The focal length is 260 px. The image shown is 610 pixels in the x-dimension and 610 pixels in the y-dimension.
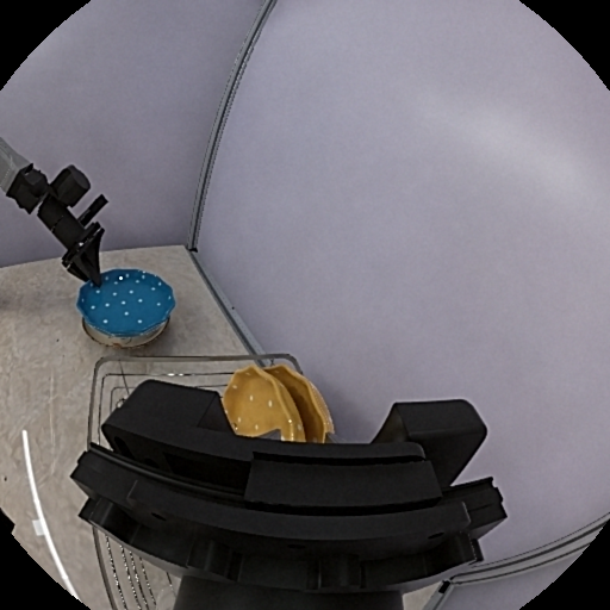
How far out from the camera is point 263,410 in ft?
0.938

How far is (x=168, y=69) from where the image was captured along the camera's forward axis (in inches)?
16.39

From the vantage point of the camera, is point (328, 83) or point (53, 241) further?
point (53, 241)

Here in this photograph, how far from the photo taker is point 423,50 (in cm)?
20.9

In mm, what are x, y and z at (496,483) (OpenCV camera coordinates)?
(277, 258, 233)

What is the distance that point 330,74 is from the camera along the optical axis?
333 millimetres

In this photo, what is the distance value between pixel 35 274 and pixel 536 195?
100.0 centimetres

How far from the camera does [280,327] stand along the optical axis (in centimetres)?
54.6

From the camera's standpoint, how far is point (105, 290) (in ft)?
1.289

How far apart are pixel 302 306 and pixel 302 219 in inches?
6.39

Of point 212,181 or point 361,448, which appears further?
point 212,181

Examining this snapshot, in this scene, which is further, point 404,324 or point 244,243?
point 244,243

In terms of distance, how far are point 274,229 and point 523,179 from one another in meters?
0.446

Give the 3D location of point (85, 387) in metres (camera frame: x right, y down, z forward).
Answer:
(-0.378, 0.142, 0.310)

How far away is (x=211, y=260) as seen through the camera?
771 millimetres

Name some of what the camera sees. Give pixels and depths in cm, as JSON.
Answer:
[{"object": "metal wire dish rack", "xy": [89, 430], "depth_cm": 19.2}, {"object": "blue plate", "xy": [147, 300], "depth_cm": 42.8}]

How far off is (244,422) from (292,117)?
1.806ft

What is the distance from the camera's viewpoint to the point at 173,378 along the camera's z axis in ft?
1.347
